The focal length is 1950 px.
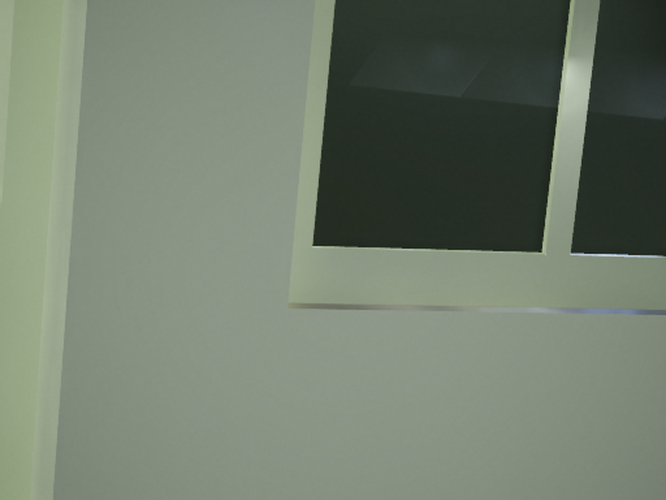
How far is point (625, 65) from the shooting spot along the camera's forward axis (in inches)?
167.85

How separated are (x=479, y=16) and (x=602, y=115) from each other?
37.3 centimetres

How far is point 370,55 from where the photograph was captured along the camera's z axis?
4.07 m

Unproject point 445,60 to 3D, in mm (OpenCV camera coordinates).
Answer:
(238, -400, 4124)

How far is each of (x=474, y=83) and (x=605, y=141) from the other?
13.56 inches

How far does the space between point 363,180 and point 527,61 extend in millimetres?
441

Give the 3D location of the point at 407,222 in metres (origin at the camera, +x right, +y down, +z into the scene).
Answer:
(0.160, -0.060, 4.172)

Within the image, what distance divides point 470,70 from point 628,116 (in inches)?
15.63

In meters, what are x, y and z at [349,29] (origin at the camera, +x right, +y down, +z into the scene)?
(0.034, -0.457, 4.041)

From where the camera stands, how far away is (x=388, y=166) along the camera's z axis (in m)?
4.13

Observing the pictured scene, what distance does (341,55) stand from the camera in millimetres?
4047

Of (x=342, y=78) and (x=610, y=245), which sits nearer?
(x=342, y=78)

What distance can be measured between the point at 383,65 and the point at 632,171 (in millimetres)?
645

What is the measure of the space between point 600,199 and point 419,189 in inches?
17.00

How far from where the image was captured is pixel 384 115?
4.11 meters

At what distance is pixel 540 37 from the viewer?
13.728 feet

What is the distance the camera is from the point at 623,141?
14.108 ft

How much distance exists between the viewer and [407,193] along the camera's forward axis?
415.8 centimetres

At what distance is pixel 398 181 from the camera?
4.15 metres
